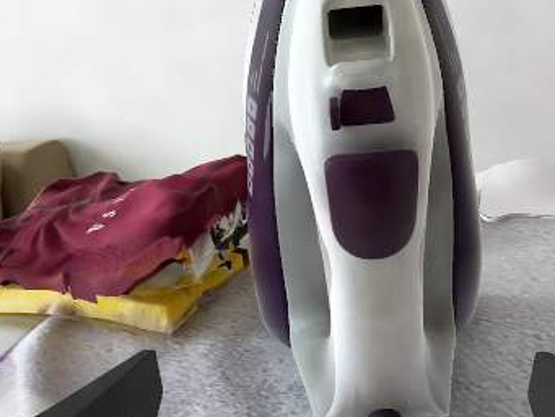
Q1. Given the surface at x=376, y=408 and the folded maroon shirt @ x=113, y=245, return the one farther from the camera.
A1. The folded maroon shirt @ x=113, y=245.

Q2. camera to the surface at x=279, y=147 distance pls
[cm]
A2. 20.1cm.

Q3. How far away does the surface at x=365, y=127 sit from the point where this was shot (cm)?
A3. 13.5cm.

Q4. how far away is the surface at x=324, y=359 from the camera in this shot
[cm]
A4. 20.0cm.

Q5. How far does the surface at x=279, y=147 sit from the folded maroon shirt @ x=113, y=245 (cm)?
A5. 14.4cm.

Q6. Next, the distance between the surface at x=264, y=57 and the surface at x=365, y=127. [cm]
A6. 7.8cm.

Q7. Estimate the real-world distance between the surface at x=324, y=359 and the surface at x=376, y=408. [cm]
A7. 2.9cm.

